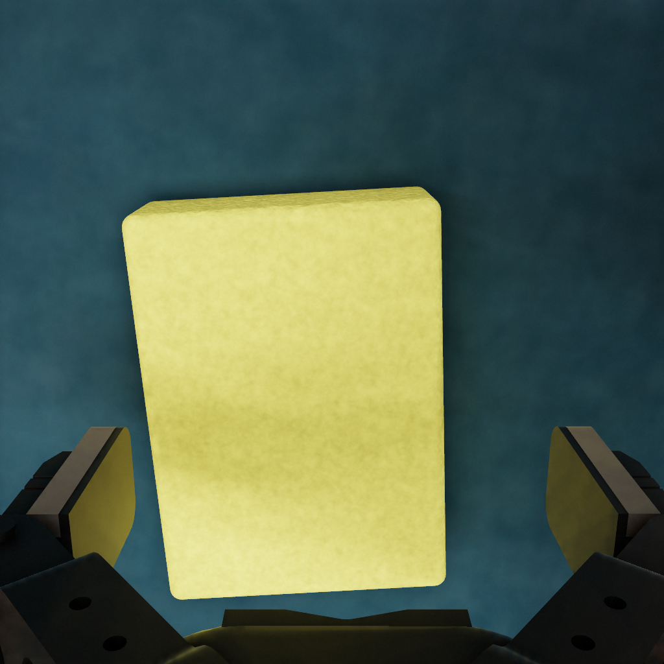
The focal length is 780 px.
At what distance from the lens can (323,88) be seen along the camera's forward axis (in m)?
0.186

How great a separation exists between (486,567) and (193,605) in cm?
8.6

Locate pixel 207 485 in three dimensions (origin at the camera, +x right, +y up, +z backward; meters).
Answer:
(-0.030, -0.037, -0.186)

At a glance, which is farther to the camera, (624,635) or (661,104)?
(661,104)

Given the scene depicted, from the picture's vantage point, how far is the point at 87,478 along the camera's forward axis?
0.132 m

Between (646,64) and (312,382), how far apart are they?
11.0cm

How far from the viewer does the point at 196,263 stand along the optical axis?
17.1cm

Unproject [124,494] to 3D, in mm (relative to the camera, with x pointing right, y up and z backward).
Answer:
(-41, -32, -153)

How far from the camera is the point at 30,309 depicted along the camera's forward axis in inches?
7.92

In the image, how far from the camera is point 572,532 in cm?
14.4

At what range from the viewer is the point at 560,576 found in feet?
0.744

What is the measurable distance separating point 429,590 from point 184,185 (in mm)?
134

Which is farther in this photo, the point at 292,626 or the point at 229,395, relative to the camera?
the point at 229,395

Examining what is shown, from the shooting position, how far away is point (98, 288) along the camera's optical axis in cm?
20.0

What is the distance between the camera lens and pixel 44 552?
0.356ft

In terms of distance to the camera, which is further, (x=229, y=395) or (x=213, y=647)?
(x=229, y=395)

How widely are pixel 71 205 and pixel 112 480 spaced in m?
0.080
